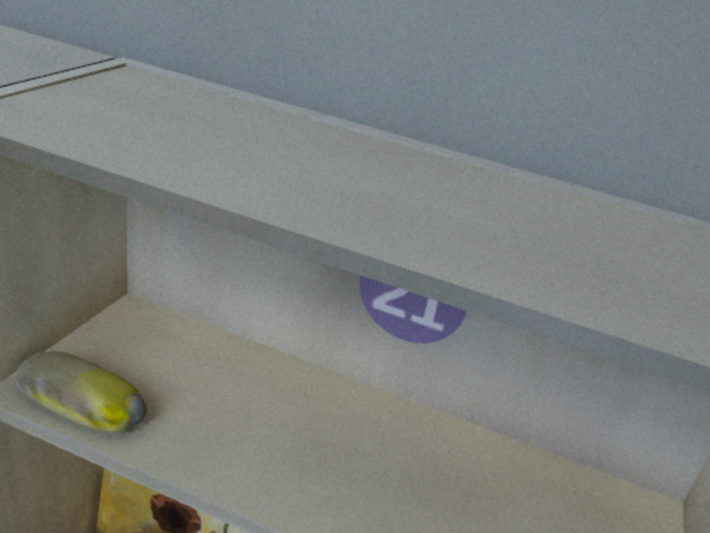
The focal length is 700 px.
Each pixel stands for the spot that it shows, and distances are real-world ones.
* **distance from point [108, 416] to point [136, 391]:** 42 millimeters
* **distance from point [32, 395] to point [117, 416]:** 106 millimeters
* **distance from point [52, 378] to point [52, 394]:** 16 millimeters
